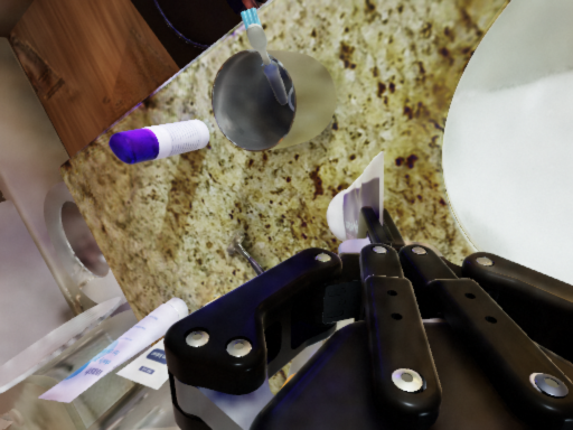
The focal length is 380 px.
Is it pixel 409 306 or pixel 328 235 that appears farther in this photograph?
pixel 328 235

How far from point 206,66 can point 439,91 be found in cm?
25.6

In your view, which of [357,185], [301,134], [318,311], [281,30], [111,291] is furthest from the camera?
[111,291]

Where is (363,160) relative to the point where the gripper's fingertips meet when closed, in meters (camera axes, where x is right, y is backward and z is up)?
(0.042, -0.225, 0.061)

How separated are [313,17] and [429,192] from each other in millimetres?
204

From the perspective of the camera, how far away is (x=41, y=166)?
1.76m

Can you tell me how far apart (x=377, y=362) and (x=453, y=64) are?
331mm

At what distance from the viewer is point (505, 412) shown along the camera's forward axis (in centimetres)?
7.1

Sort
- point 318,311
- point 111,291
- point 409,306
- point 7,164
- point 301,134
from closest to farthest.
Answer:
1. point 409,306
2. point 318,311
3. point 301,134
4. point 111,291
5. point 7,164

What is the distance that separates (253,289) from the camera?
0.10 metres

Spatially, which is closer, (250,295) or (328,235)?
(250,295)

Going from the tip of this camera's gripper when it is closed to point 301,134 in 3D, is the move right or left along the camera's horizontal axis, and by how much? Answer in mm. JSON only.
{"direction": "left", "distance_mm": 24}

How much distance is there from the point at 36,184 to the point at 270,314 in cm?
197.3

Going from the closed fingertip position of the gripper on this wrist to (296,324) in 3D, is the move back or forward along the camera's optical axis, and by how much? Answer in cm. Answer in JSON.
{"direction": "back", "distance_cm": 4.5}

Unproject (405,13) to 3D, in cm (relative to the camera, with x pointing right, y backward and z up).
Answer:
(10.5, -33.8, 17.8)

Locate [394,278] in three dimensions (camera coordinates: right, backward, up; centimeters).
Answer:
(2.8, -10.0, -1.7)

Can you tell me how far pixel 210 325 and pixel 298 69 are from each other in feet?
0.84

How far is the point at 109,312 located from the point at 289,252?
1041mm

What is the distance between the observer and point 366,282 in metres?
0.10

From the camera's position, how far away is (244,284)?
10.3cm

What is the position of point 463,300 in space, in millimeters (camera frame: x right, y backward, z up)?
(43, -92, -21)

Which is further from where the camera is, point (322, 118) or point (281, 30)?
point (281, 30)

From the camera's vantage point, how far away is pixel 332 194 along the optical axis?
41.9 cm

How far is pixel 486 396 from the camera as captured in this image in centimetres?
7.4

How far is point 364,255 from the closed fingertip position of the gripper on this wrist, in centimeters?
5.2

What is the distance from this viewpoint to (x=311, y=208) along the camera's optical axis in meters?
0.44

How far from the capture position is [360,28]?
35.8cm
